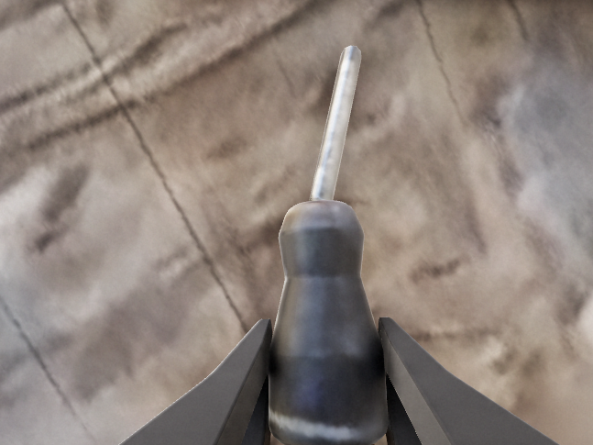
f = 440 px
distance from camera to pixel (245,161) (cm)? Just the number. 15
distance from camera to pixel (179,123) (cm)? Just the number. 15
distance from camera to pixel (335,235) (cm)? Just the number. 10
